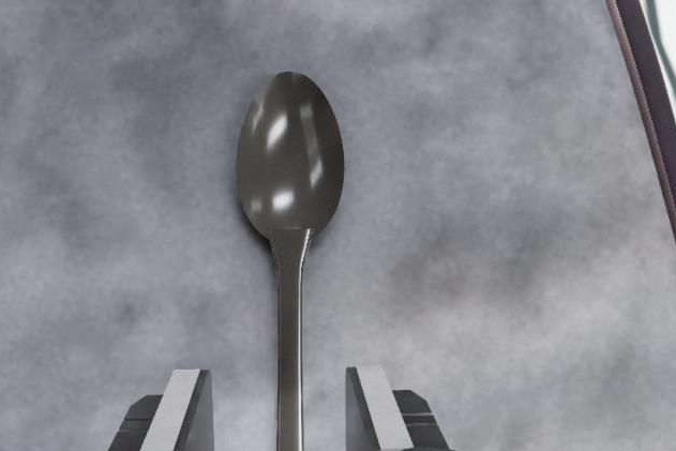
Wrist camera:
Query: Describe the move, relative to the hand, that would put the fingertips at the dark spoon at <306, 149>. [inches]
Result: Right 0.3 inches; up 1.9 inches; forward 2.0 inches.
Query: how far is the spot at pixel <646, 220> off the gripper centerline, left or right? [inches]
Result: Right 3.5 inches.
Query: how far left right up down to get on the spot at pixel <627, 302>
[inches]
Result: Right 3.3 inches; up 0.5 inches.
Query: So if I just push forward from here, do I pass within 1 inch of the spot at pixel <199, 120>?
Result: No.
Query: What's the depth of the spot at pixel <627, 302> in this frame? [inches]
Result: 7.5 inches.
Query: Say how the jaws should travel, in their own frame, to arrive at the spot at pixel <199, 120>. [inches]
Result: Left 0.8 inches; up 2.1 inches; forward 2.1 inches.
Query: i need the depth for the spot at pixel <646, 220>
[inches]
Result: 7.5 inches.
